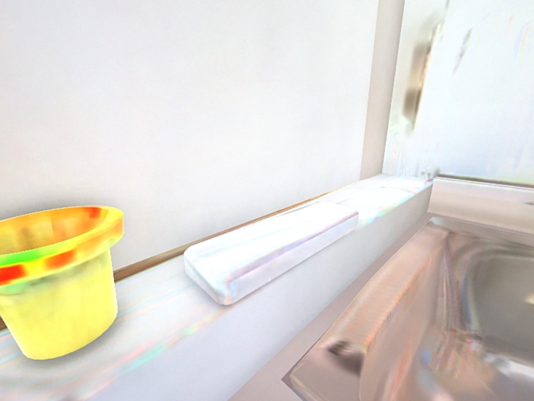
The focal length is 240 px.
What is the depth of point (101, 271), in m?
0.116
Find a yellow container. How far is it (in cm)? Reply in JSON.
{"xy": [51, 254], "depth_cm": 8.9}
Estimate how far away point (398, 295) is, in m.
0.234
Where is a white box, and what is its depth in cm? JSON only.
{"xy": [271, 239], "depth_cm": 18.5}
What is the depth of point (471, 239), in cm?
35.2
